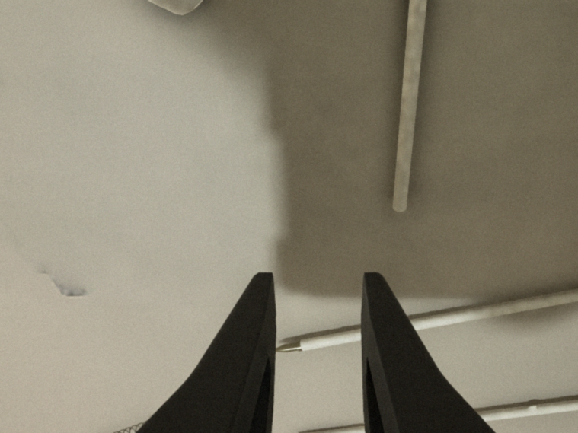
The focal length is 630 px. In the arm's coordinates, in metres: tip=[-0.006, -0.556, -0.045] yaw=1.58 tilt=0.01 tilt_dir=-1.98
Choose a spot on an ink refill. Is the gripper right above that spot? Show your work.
Ink refill: at (412, 75)
Where the gripper would land: (320, 196)
Error right in the picture ≈ 0.017 m
Error up in the picture ≈ 0.032 m
Picture right, in the arm's axes = (cos(yaw), sin(yaw)) = (cos(1.58), sin(1.58)) = (-0.009, 1.000)
Picture up, in the arm's axes = (-sin(yaw), cos(yaw)) = (-1.000, -0.009)
Move = error right × picture right + error up × picture up = 0.017 × (-0.009, 1.000) + 0.032 × (-1.000, -0.009) = (-0.032, 0.017) m
Goal = tip + move = (-0.006, -0.556) + (-0.032, 0.017) = (-0.038, -0.539) m
Length of the move = √((-0.032)² + 0.017²) = 0.036 m
Lined up (within 0.02 m)? 0.036 ≥ 0.02, so no
